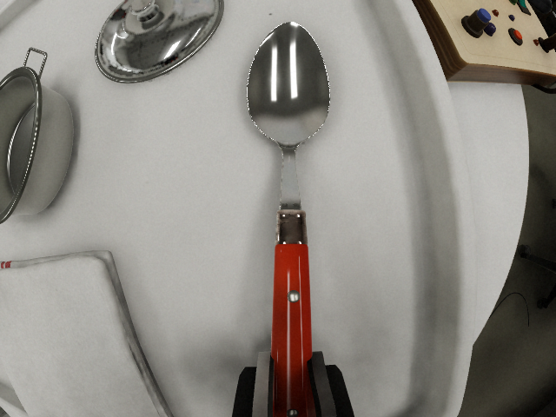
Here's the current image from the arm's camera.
how much deeper in the frame is the red-handled utensil at column 303, row 91 than the surface at column 466, row 193
0.023 metres

Find the distance between the surface at column 194, row 161 and the camera.
0.124 metres

the depth at the surface at column 32, row 75?
0.085 metres

Relative to the camera, is the surface at column 526, row 363 nearer than the surface at column 330, row 190? (yes/no)
No

In this picture, how far from the camera is the surface at column 222, row 208?
0.124 metres

